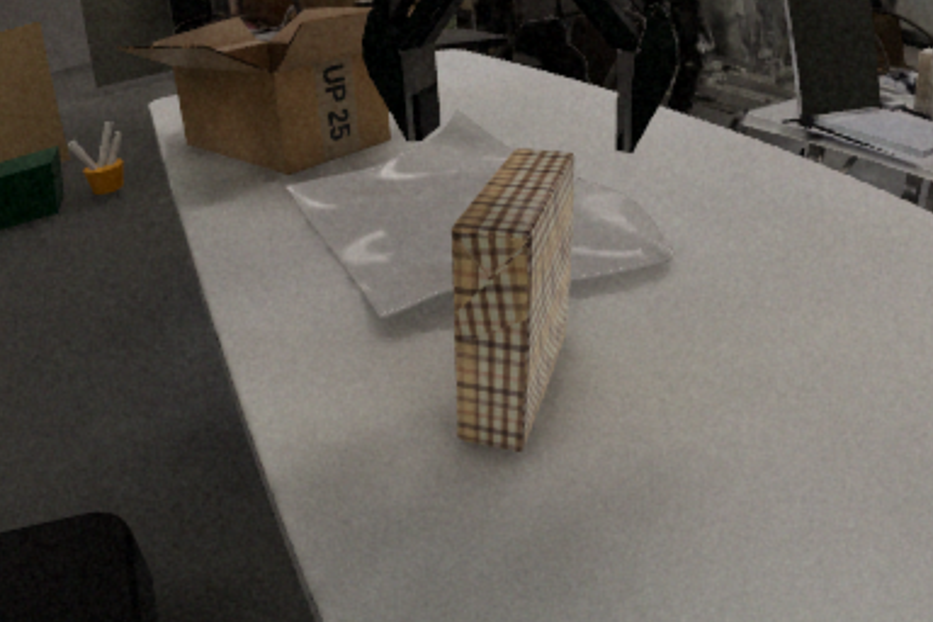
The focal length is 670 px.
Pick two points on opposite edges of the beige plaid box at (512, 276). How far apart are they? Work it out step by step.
Actual span ≈ 13.2 cm
Opposite edges: (512, 153), (512, 448)
Span in the image = 448 - 153 = 295 px
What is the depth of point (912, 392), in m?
0.271
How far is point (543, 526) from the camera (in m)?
0.242
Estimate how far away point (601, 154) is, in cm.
61.7
